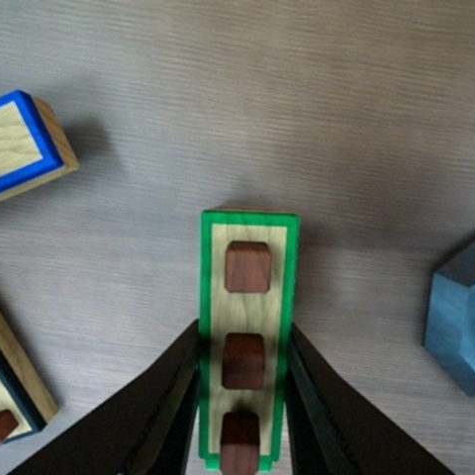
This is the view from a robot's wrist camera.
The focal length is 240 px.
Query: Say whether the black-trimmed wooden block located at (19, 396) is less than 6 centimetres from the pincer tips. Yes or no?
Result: No.
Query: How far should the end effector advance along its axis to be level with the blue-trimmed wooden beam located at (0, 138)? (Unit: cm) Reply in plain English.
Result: 3.2 centimetres in the pointing direction.
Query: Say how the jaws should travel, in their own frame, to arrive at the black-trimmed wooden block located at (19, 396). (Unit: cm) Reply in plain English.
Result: You'd move 13.3 centimetres left, 6.8 centimetres down and 1.6 centimetres forward.
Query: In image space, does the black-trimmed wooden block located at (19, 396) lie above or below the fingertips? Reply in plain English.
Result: In the image, the black-trimmed wooden block located at (19, 396) is below the fingertips.
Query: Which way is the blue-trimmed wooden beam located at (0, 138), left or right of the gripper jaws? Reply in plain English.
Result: The answer is left.
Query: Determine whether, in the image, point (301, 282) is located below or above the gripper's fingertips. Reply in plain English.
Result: In the image, point (301, 282) is above the gripper's fingertips.
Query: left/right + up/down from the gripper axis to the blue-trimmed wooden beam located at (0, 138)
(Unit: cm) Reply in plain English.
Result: The in-plane displacement from the gripper axis to the blue-trimmed wooden beam located at (0, 138) amounts to 10.0 centimetres left and 7.2 centimetres up.
